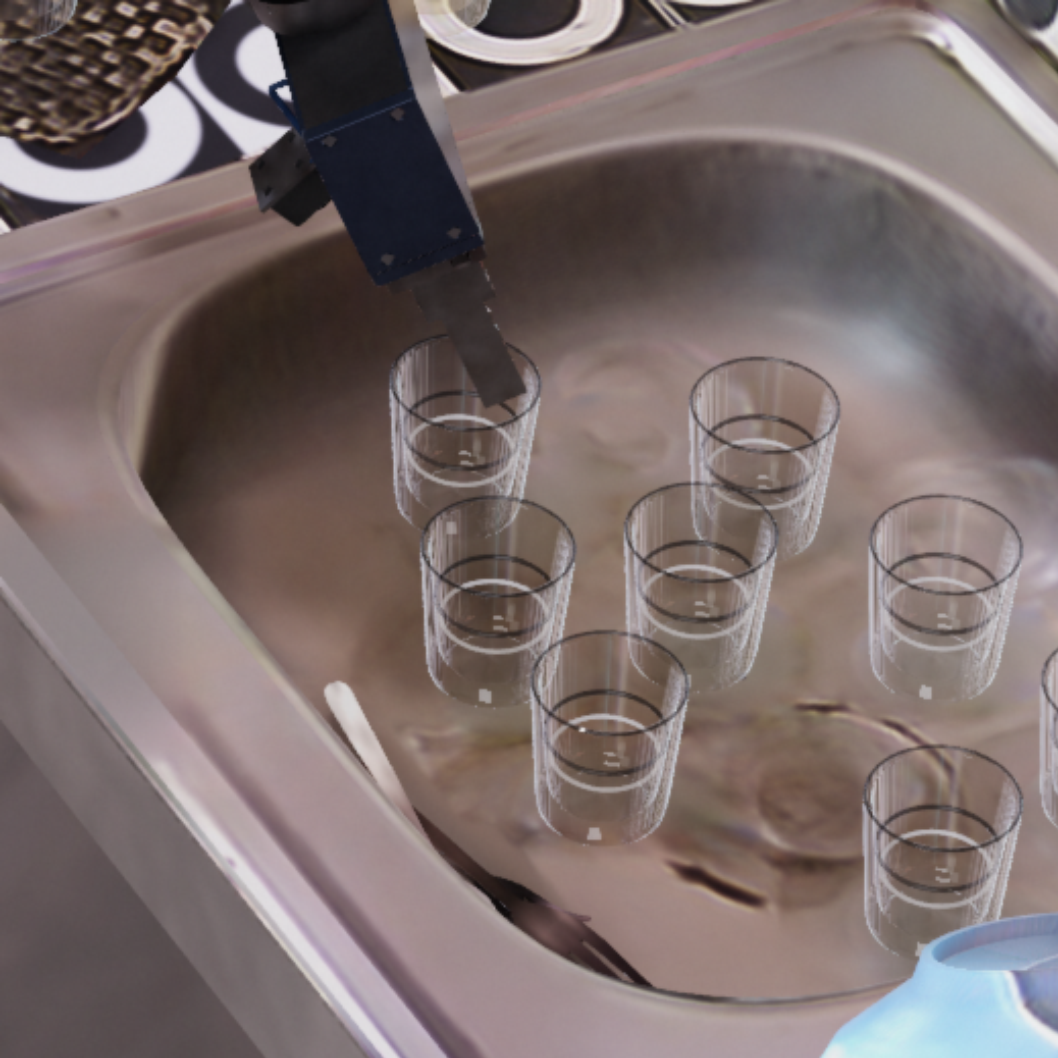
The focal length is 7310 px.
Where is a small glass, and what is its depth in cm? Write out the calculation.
Position in the image: (963, 842)
Edges: (864, 854), (1013, 851)
Size in pixels = √((1013 − 864)² + (854 − 851)²) = 149 px
Actual size ≈ 5.3 cm
Depth = focal length × actual size ÷ size in pixels = 7310 × 5.3 ÷ 149 = 260.0 cm
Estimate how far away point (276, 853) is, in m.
2.54
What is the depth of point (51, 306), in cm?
275.4
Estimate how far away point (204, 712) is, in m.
2.59
